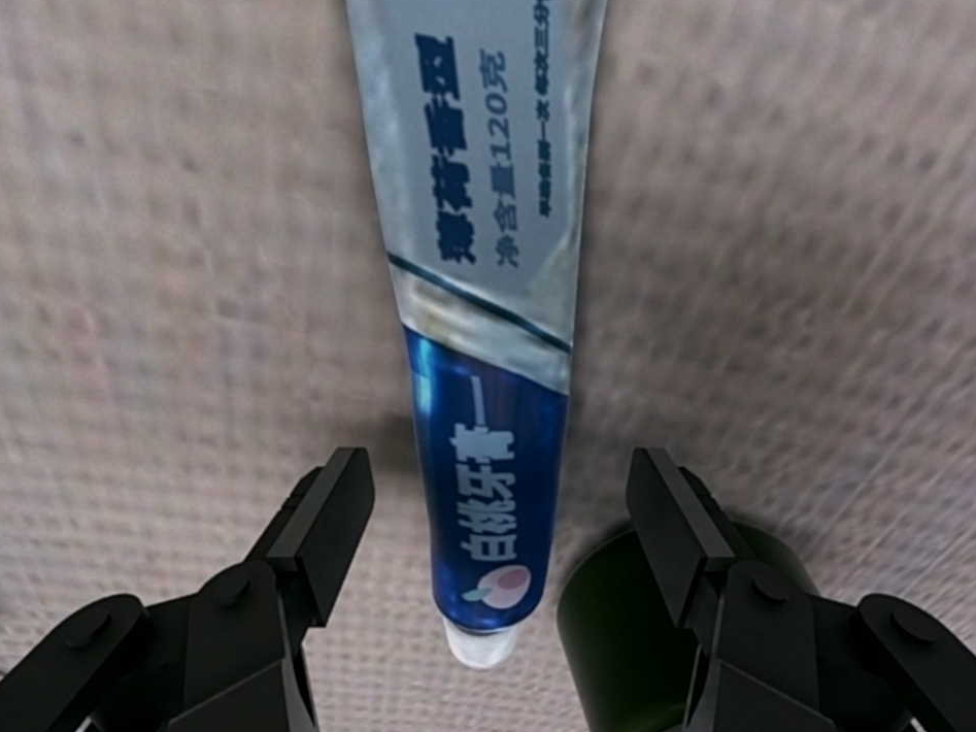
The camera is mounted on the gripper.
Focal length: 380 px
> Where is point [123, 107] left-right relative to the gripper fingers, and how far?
About 0.085m left.
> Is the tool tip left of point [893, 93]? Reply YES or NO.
YES
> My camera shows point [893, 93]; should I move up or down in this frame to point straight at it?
Head up to aim at point [893, 93].
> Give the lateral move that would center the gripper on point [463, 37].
Maybe 0.007m left.
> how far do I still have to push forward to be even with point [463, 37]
0.009m ahead.
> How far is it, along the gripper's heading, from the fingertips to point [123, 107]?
Around 0.016m to go.
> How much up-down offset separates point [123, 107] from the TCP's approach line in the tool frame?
Offset is 0.089m up.
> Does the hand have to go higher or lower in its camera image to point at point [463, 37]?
Up, in the camera frame.
